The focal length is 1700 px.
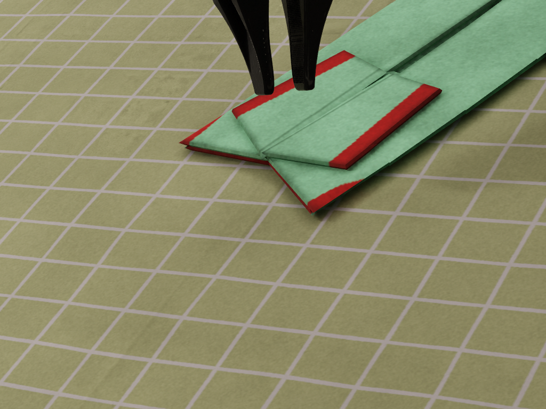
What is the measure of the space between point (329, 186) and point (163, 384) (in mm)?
186

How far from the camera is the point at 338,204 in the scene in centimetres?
109.8

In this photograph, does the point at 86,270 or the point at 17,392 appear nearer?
the point at 17,392

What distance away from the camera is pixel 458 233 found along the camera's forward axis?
3.395 feet

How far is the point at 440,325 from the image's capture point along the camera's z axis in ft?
3.177

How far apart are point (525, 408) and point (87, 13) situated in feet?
2.227

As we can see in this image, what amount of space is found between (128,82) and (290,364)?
40.8 cm

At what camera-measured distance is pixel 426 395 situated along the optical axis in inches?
36.34

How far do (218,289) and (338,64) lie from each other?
0.237 meters

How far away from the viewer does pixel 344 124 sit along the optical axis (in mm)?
1148

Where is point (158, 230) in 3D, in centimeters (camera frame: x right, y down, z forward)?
(-7.7, 1.7, 113.5)

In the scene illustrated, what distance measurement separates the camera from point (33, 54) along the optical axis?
140.8 cm

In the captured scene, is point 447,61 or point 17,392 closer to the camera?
point 17,392

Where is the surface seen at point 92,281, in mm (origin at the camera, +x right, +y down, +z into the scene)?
(-118, 50, 1108)

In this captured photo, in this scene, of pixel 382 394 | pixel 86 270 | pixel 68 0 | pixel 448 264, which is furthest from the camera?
pixel 68 0

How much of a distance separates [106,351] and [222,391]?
3.89 inches

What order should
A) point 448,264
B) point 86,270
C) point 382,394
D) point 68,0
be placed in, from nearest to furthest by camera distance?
point 382,394 < point 448,264 < point 86,270 < point 68,0

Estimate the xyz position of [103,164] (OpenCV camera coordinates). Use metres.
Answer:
(-0.122, -0.029, 1.227)

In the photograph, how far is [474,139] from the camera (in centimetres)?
111.4

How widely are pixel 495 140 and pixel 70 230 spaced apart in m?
0.297

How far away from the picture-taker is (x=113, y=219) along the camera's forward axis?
116.3 centimetres

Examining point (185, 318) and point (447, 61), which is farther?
point (447, 61)

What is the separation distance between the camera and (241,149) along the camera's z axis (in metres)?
1.169
